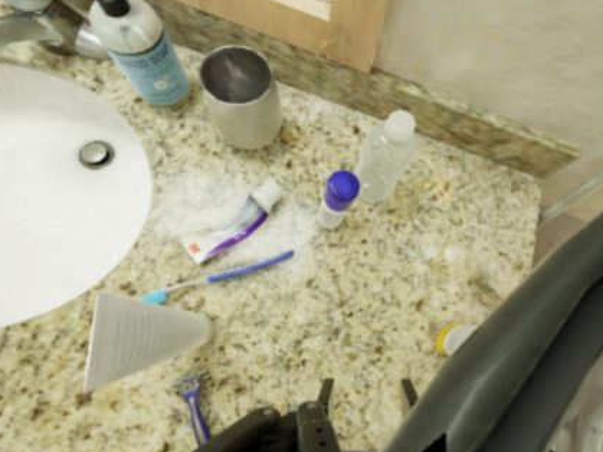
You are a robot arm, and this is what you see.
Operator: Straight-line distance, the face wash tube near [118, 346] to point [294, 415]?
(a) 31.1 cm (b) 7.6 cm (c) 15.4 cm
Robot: (c)
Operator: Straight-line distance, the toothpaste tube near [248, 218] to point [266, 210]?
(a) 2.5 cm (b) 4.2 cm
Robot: (a)
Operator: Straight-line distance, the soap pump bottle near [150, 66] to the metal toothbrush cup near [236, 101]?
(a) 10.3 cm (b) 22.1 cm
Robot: (a)
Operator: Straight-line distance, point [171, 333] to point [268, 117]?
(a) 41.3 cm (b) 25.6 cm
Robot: (b)
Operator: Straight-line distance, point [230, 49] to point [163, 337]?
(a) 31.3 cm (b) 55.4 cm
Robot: (a)
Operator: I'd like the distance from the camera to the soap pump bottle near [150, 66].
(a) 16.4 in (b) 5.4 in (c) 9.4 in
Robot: (a)
